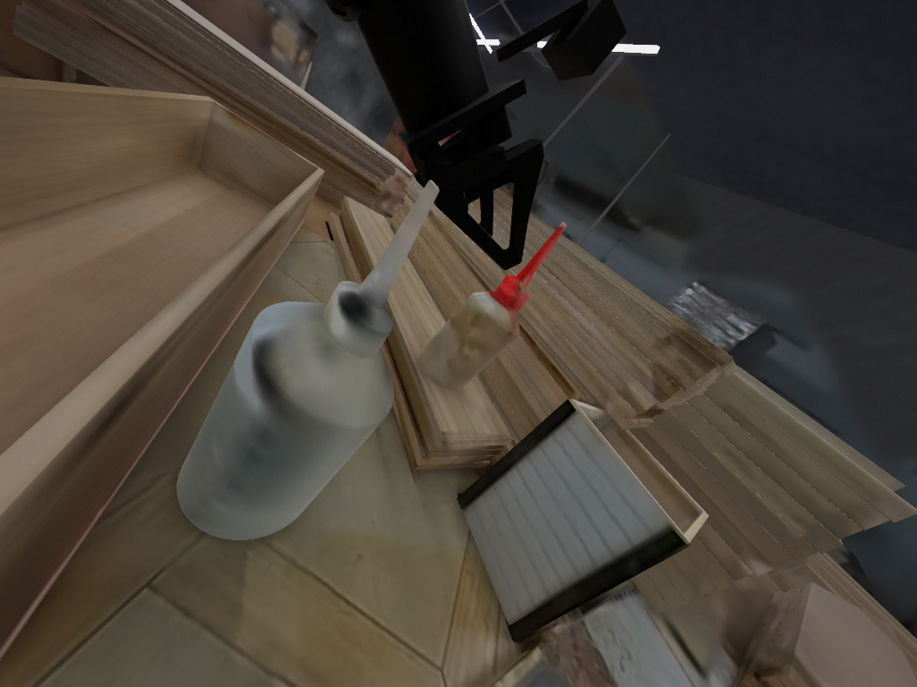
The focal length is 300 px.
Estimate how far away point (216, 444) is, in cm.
13.9
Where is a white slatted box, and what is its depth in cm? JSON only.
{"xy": [576, 521], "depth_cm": 20.9}
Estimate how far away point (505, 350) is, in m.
0.360
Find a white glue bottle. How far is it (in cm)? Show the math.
Position in the image: (273, 438)
Edge pixels: (217, 394), (348, 459)
Size in pixels = √((348 − 217)² + (459 − 394)²) = 146 px
Real size ≈ 6.7 cm
Distance from the camera = focal length × real size ÷ size in pixels = 300 × 6.7 ÷ 146 = 13.8 cm
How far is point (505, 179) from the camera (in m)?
0.177
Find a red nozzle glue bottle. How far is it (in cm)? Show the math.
Position in the image: (478, 339)
Edge pixels: (433, 381), (505, 303)
Size in pixels = √((505 − 433)² + (381 − 303)²) = 106 px
Real size ≈ 10.1 cm
Distance from the camera = focal length × real size ÷ size in pixels = 300 × 10.1 ÷ 106 = 28.6 cm
